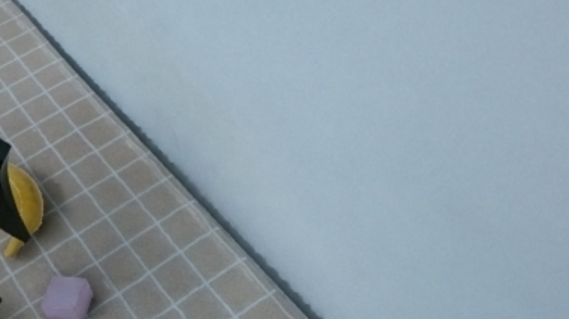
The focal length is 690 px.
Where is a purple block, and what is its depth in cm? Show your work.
Position in the image: (63, 307)
Endpoints: (46, 292), (88, 307)
Span in pixels = √((88 − 46)² + (307 − 292)²) = 45 px
True span ≈ 4.5 cm
Distance = focal length × true span / span in pixels = 690 × 4.5 / 45 = 69.0 cm
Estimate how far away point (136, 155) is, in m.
0.815
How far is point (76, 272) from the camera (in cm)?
71.6
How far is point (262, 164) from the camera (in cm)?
58.5
